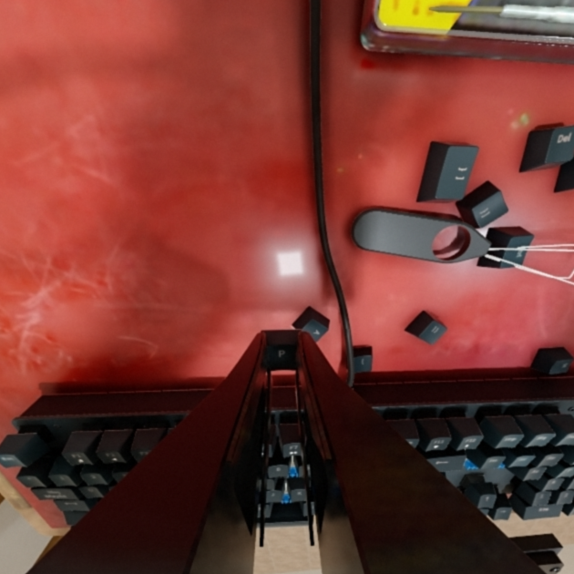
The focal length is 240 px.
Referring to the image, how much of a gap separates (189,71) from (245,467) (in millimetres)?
154

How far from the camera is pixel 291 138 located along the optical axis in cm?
11.1

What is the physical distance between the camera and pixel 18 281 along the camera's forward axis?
0.14 m

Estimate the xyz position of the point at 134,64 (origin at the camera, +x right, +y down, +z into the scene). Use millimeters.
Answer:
(-64, -93, 98)

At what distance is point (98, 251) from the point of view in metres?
0.13

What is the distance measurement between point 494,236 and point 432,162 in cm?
5.7

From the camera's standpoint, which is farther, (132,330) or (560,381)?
(560,381)

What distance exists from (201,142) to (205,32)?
3.9 centimetres

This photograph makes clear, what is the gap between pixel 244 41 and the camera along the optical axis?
0.317 feet

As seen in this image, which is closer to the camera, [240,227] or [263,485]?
[263,485]

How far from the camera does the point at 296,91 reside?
0.10 m

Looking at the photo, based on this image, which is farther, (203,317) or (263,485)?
(203,317)

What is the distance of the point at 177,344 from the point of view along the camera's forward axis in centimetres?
15.8

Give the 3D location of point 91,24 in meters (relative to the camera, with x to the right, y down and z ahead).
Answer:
(-0.077, -0.104, 0.092)

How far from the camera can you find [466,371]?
17.8 centimetres

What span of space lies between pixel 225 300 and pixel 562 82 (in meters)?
0.19

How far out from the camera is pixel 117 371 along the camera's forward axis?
16.5 cm
